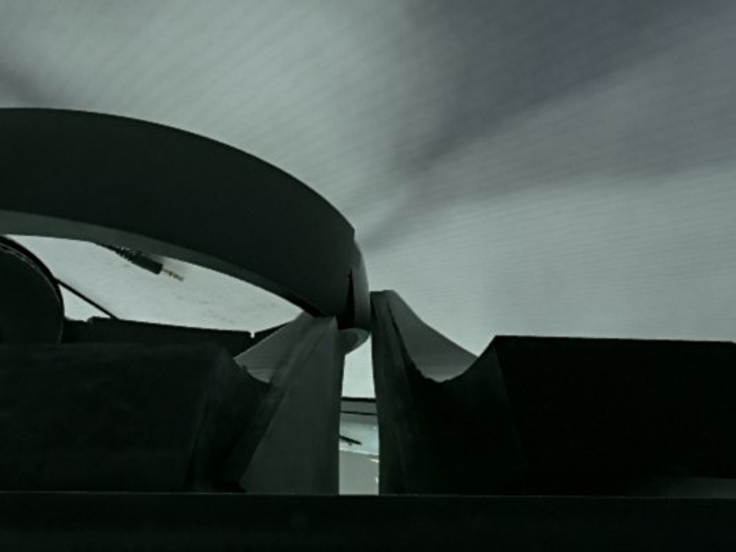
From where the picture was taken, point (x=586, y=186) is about 0.145 metres away.
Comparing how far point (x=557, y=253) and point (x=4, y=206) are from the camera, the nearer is point (x=4, y=206).
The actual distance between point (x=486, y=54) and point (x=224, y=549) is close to 0.116 metres.
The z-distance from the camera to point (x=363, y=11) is 0.107 metres.
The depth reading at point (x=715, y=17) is 0.095 metres.
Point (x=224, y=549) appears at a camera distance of 0.026 metres.
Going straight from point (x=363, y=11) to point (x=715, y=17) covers 0.073 metres.
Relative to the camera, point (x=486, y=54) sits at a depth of 0.111 metres.
